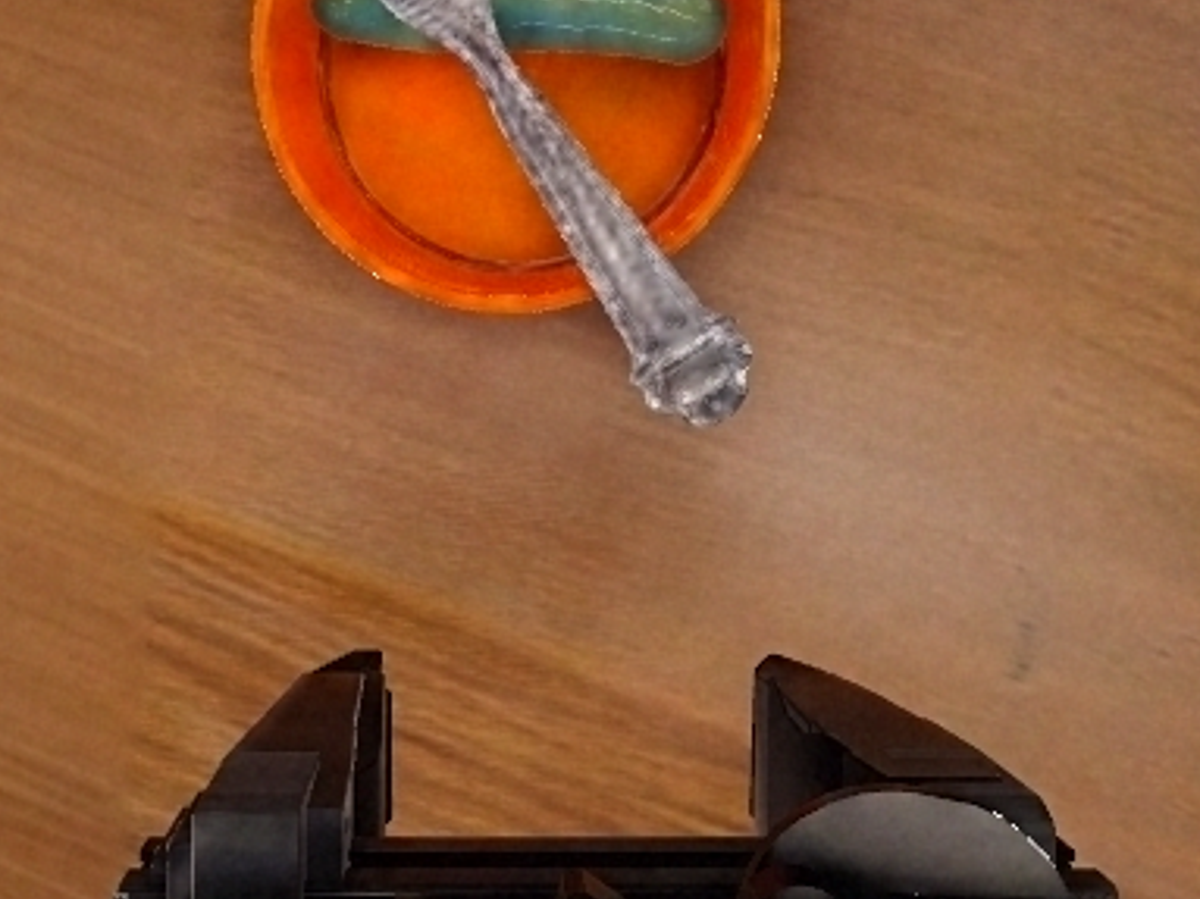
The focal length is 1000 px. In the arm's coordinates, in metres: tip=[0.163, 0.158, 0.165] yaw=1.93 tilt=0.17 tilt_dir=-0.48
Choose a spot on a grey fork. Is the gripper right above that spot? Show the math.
Grey fork: at (668, 346)
Spot straight below the gripper: (577, 576)
Gap right in the image ≈ 0.016 m
Gap up in the image ≈ 0.054 m
Image right, in the arm's axes = (cos(yaw), sin(yaw)) = (cos(1.93), sin(1.93)) = (-0.352, 0.936)
Image up, in the arm's axes = (-sin(yaw), cos(yaw)) = (-0.936, -0.352)
Move = gap right × image right + gap up × image up = 0.016 × (-0.352, 0.936) + 0.054 × (-0.936, -0.352) = (-0.056, -0.004) m
New position = tip + move = (0.163, 0.158) + (-0.056, -0.004) = (0.107, 0.154) m
Distance to move = √((-0.056)² + (-0.004)²) = 0.056 m
Lined up (within 0.02 m)? 0.056 ≥ 0.02, so no
